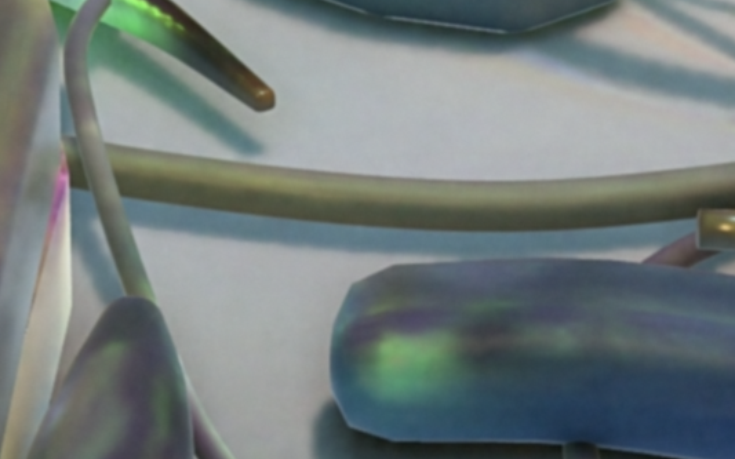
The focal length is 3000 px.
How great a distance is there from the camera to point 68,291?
0.259 metres

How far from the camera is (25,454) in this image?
9.19 inches

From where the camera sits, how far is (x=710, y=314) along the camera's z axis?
240 millimetres

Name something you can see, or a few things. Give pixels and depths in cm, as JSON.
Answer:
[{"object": "beige electrical cord", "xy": [142, 167], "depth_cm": 28.0}]

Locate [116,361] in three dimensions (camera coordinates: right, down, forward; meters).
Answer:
(-0.020, 0.010, 0.238)

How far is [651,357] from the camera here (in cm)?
23.9

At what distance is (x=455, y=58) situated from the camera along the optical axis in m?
0.317

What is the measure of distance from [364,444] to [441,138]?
0.190 ft

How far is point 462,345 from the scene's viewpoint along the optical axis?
9.47 inches

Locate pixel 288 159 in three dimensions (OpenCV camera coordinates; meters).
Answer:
(-0.008, -0.007, 0.294)

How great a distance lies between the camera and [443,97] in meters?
0.308

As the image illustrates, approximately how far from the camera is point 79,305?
0.268 metres

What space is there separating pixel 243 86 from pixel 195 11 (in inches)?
1.27
